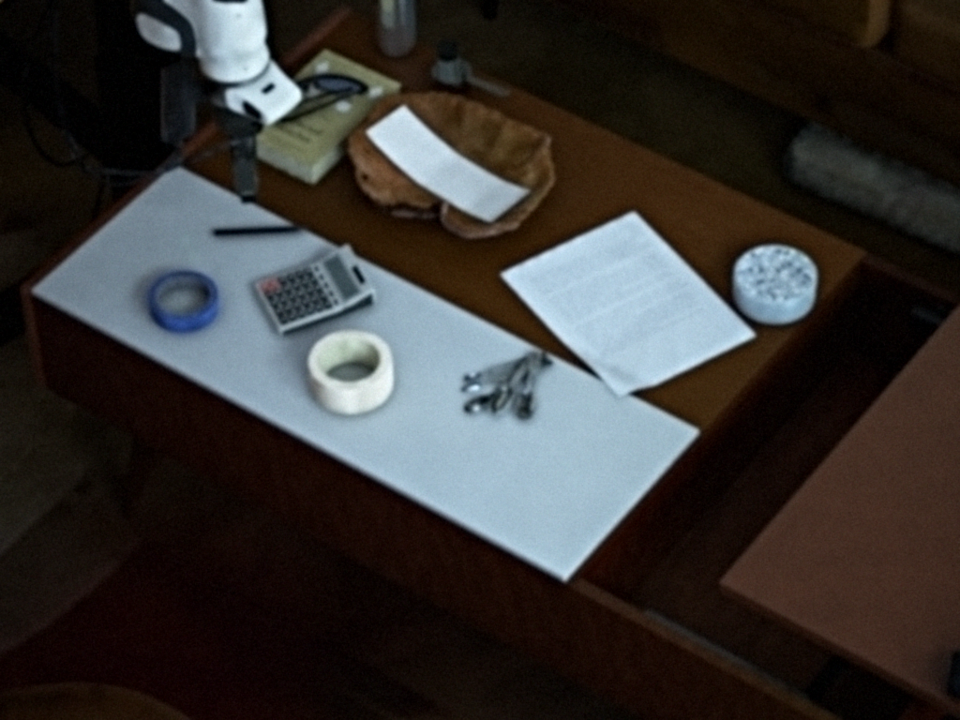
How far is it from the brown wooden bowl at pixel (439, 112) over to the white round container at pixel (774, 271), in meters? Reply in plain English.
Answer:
Between the brown wooden bowl at pixel (439, 112) and the white round container at pixel (774, 271), the distance is 0.56 meters.
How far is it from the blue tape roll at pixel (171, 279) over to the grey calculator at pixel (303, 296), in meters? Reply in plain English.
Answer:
Between the blue tape roll at pixel (171, 279) and the grey calculator at pixel (303, 296), the distance is 0.18 meters.
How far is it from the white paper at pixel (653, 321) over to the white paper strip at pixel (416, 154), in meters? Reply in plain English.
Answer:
Between the white paper at pixel (653, 321) and the white paper strip at pixel (416, 154), the distance is 0.44 meters.
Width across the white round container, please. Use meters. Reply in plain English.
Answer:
The white round container is approximately 0.11 meters in width.
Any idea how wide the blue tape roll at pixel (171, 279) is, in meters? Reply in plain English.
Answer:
The width of the blue tape roll at pixel (171, 279) is 0.09 meters.
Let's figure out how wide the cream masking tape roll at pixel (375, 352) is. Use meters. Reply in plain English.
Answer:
To fit around the cream masking tape roll at pixel (375, 352), the fingers should spread 0.10 meters.
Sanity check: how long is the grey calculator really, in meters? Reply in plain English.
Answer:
Measured along its longest side, the grey calculator is about 0.14 meters.
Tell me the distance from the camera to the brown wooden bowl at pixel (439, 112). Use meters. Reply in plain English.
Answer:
Relative to the camera, the brown wooden bowl at pixel (439, 112) sits at a depth of 4.53 meters.
